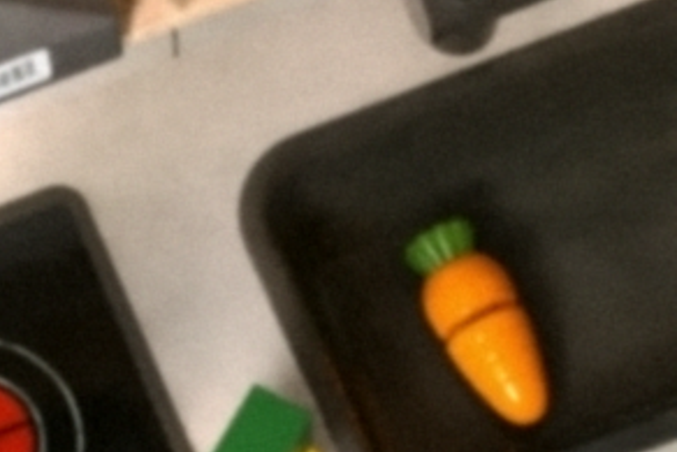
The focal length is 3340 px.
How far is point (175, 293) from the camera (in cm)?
137.0
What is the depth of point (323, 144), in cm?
138.3
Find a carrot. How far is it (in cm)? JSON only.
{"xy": [471, 302], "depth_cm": 138.7}
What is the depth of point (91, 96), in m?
1.402
